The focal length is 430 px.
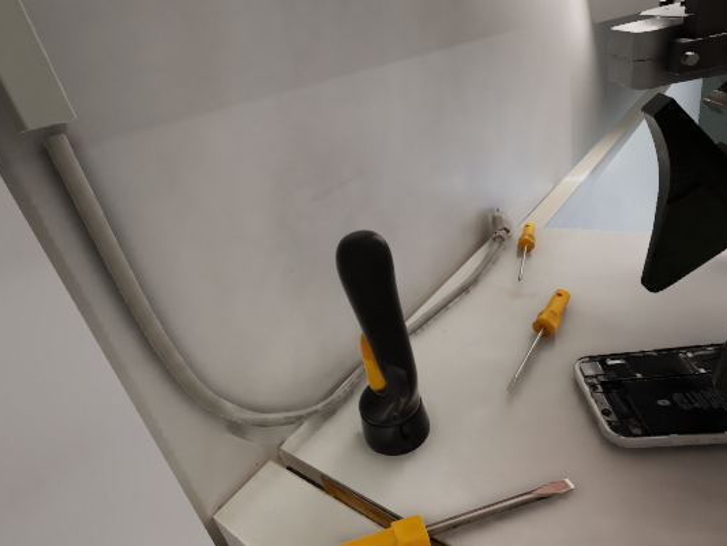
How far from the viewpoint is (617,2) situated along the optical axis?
2.450 feet

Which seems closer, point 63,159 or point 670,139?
point 63,159

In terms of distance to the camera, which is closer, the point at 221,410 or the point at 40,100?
the point at 40,100

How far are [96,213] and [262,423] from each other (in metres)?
0.156

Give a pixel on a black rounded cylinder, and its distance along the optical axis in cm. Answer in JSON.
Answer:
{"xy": [368, 284], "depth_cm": 22.9}

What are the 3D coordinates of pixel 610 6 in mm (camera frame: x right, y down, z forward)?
(423, -458, 756)

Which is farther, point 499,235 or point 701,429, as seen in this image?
point 499,235

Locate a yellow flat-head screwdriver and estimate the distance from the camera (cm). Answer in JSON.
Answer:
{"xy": [398, 528], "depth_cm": 21.7}

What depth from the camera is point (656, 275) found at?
289 mm

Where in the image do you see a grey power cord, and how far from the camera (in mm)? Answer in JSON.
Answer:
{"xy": [173, 362], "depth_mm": 228}

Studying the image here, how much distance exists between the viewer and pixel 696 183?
0.259m

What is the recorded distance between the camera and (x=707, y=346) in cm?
29.3

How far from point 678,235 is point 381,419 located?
216 millimetres

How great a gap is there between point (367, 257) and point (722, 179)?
8.41 inches

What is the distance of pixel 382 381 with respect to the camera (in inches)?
10.30

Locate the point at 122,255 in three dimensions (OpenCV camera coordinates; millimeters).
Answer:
(-115, -8, 202)

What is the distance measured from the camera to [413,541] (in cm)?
21.1

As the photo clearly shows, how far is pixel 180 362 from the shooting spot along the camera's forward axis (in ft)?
0.757

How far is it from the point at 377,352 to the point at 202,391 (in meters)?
0.102

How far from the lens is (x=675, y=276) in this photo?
0.288 m
